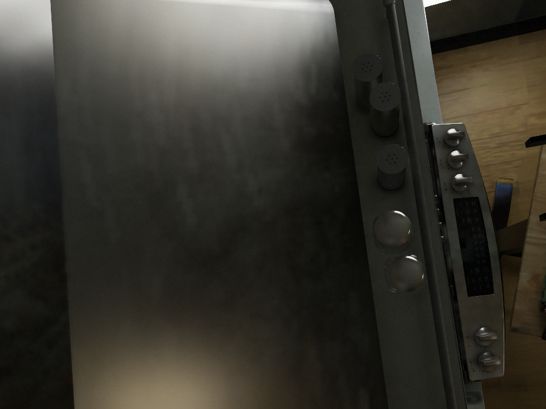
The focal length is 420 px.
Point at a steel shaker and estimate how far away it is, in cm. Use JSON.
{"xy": [387, 95], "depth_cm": 43.4}
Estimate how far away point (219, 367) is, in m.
0.311
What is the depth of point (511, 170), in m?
2.052
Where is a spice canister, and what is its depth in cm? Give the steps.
Pixel: (392, 163)
Edges: (377, 167), (406, 167)
Apparent size = 406 - 377 = 29 px
Real size: about 2.9 cm
Distance = focal length * real size / apparent size = 420 * 2.9 / 29 = 42.0 cm
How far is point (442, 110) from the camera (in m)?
2.148
